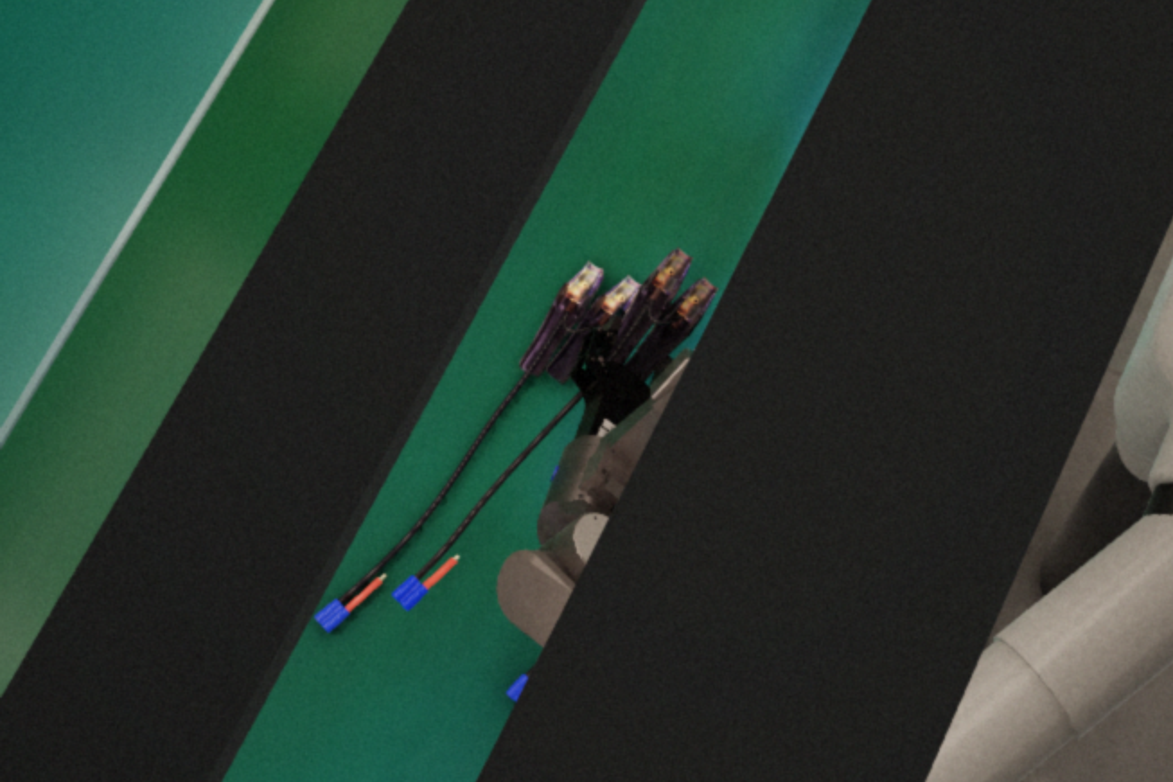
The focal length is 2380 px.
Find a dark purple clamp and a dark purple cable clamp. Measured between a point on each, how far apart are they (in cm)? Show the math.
Dark purple clamp: at (635, 324), depth ~ 202.9 cm
Dark purple cable clamp: at (566, 317), depth ~ 216.3 cm
Difference in the image plane ~ 6.5 cm
Depth difference = 216.3 - 202.9 = 13.4 cm
Distance = sqrt(difference in the image plane**2 + depth difference**2) = sqrt(6.5**2 + 13.4**2) = 14.9 cm
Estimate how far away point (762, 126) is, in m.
2.249
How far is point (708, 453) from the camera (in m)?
0.738
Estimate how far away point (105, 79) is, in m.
2.251
